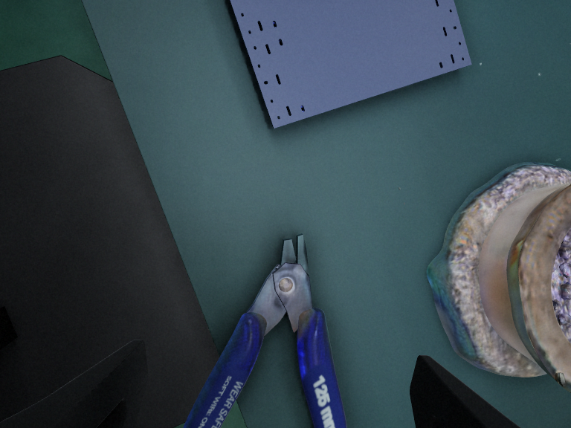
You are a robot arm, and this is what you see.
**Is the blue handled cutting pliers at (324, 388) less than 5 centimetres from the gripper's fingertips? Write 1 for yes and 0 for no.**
0

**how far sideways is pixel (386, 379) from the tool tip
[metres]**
right 0.051 metres

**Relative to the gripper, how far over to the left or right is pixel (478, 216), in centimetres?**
right 9.5 centimetres

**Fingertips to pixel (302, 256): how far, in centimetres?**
roughly 7.1 centimetres

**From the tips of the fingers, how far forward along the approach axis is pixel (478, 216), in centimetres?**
roughly 9.6 centimetres

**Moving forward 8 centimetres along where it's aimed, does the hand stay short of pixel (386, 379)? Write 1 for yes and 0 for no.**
0

